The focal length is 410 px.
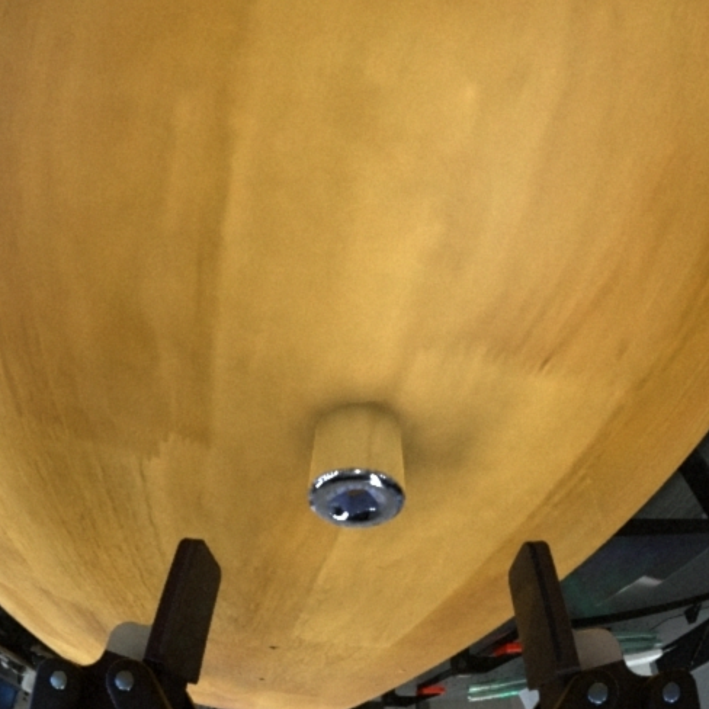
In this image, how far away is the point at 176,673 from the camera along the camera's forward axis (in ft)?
0.225

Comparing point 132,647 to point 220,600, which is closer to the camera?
point 132,647

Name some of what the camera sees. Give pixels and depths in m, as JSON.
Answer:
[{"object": "shiny metal cylinder", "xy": [352, 499], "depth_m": 0.114}]

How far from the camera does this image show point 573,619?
1.071 feet

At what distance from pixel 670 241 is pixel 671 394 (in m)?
0.063

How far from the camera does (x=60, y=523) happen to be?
7.21 inches

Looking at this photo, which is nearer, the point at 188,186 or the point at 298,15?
the point at 298,15

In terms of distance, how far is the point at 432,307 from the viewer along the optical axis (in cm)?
10.5

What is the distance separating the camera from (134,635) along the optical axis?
7.2cm

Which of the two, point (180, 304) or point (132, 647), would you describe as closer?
point (132, 647)

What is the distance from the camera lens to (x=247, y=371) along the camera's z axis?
11.8 cm

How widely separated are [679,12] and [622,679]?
165mm

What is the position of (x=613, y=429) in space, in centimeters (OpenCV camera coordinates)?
(9.6, 2.8, 12.8)

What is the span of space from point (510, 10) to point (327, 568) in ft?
0.732

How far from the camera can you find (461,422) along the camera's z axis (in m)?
0.126

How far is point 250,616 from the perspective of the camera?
228mm

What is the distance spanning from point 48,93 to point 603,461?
0.225m

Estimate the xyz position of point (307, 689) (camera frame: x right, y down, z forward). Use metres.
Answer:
(-0.065, 0.407, 0.375)
